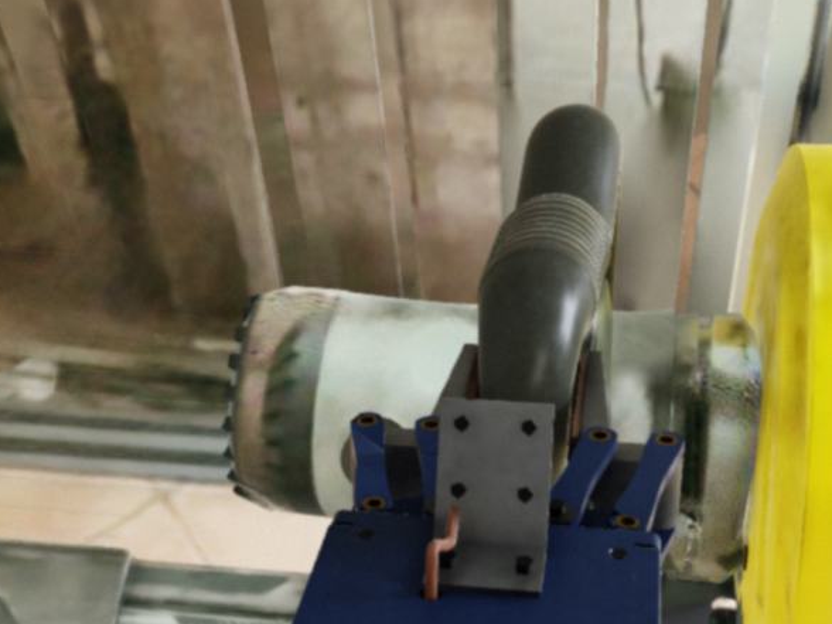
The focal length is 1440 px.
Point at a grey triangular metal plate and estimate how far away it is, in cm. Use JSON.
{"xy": [72, 590], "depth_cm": 95.7}
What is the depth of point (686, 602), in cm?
86.8
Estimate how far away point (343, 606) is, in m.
0.325
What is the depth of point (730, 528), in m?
0.598
